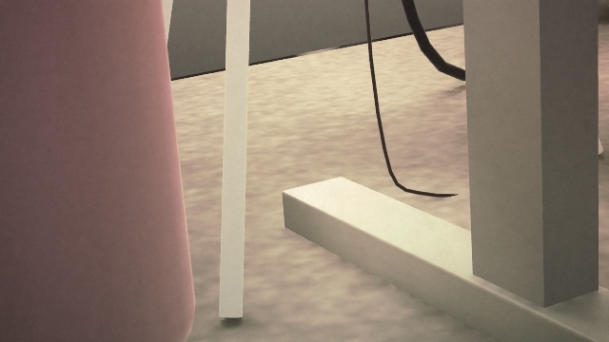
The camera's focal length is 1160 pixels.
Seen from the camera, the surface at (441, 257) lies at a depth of 89 centimeters.
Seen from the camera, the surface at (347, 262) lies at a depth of 100 centimeters.
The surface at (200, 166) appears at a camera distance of 131 centimeters.
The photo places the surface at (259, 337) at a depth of 86 centimeters.
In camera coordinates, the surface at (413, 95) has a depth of 157 centimeters.
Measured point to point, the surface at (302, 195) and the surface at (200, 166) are 27 centimeters apart.
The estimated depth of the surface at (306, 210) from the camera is 105 centimeters.
